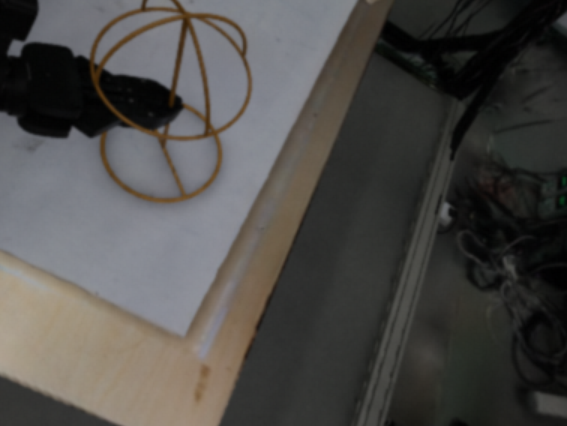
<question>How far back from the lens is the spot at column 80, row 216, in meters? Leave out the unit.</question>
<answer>0.58</answer>
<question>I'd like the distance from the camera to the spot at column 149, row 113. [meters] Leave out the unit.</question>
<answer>0.51</answer>
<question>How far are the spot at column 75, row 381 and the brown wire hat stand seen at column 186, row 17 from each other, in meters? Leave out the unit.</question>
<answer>0.42</answer>
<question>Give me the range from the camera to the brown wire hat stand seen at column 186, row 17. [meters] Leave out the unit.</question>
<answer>0.41</answer>
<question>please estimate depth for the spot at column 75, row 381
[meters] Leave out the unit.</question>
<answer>0.54</answer>
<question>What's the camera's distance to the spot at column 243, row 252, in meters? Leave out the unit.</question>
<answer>0.66</answer>
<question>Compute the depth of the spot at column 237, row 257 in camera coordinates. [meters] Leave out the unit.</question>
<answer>0.65</answer>
